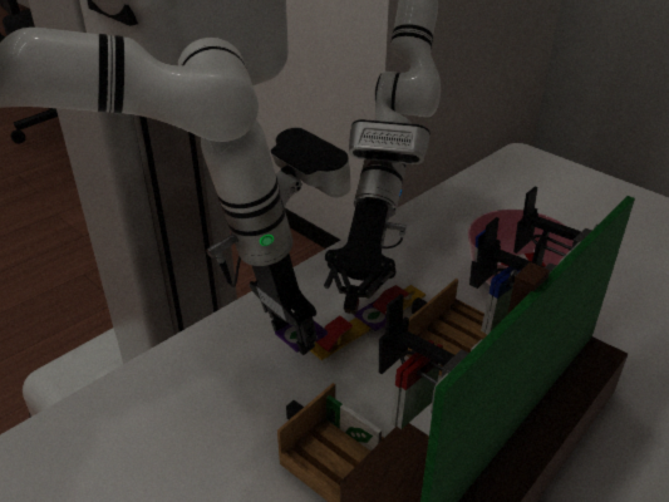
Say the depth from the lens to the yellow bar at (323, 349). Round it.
33 in
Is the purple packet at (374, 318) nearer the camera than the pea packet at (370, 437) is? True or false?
false
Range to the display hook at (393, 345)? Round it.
23 in
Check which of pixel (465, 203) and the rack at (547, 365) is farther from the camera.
pixel (465, 203)
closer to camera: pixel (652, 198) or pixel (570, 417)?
pixel (570, 417)
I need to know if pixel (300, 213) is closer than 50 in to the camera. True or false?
false
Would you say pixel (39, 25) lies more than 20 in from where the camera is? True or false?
true
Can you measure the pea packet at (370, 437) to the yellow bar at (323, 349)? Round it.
7 in
